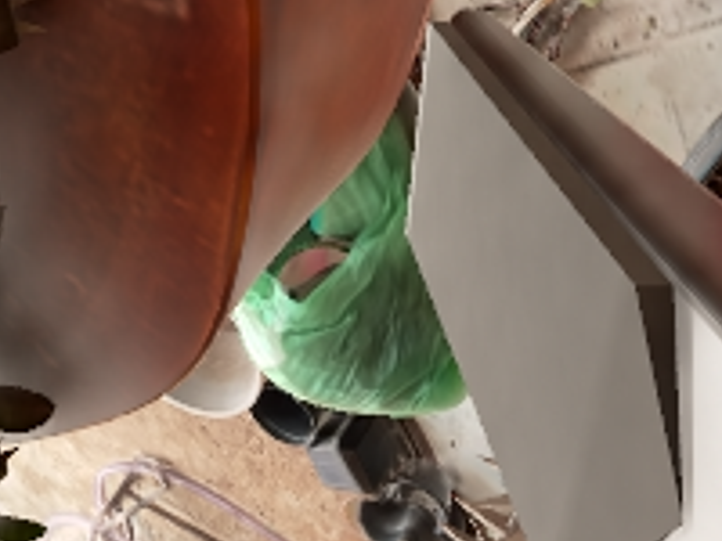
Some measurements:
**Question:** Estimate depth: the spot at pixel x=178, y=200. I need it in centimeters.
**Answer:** About 22.8 centimeters

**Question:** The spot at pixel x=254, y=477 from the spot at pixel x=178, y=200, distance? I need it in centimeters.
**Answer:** About 159.9 centimeters

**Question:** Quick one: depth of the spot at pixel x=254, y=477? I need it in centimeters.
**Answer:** About 176.1 centimeters

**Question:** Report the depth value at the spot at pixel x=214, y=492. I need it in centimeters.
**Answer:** About 184.6 centimeters

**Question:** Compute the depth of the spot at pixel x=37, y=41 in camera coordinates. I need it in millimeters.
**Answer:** About 215 millimeters

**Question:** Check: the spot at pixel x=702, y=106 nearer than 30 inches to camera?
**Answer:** No

